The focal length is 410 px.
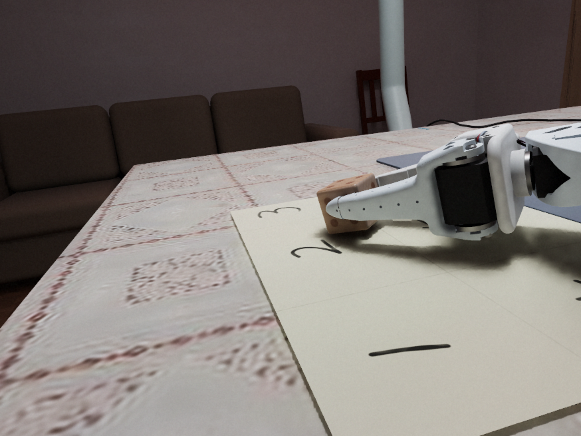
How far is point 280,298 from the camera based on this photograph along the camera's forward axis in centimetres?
18.7

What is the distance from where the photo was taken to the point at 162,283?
223mm

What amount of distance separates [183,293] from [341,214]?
99 mm

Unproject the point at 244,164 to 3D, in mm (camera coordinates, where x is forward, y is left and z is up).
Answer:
(576, 65, 75)

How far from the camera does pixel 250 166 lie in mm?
555

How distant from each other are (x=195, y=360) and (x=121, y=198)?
333 mm

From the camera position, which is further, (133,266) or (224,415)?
(133,266)

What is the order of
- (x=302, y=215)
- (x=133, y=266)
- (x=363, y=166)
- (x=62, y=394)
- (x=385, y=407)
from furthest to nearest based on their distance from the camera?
(x=363, y=166) > (x=302, y=215) > (x=133, y=266) > (x=62, y=394) > (x=385, y=407)

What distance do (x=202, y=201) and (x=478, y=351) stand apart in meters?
0.30

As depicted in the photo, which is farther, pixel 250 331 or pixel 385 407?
pixel 250 331

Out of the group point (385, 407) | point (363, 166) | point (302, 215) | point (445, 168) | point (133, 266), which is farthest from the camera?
point (363, 166)

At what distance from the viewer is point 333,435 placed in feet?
0.36

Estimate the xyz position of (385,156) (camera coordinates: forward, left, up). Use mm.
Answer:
(529, -124, 81)

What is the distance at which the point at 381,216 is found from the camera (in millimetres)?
222

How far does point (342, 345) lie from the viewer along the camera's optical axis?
5.85 inches

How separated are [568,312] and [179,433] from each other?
5.71 inches

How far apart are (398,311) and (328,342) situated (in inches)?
1.37

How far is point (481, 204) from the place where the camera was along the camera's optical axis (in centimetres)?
19.3

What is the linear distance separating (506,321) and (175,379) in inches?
4.86

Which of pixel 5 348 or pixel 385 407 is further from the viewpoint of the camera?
pixel 5 348

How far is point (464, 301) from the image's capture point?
6.63 inches

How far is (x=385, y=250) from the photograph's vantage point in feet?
0.75

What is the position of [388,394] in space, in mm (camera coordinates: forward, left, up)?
(123, -30, -53)
